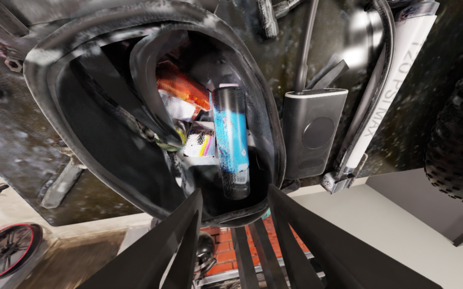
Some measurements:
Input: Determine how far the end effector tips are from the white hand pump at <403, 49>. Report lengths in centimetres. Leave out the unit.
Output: 26.0
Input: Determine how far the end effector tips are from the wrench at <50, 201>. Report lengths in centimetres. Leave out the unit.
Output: 29.5
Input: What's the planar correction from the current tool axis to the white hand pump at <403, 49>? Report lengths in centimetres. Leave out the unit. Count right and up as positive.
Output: 20.8, 11.2
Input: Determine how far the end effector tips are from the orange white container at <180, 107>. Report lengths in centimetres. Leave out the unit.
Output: 10.2
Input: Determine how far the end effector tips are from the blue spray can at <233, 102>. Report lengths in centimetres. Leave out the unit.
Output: 8.3
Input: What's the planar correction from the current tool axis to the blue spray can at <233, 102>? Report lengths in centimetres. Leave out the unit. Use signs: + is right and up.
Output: 0.1, 6.0
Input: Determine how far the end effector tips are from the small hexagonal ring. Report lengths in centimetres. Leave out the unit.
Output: 24.2
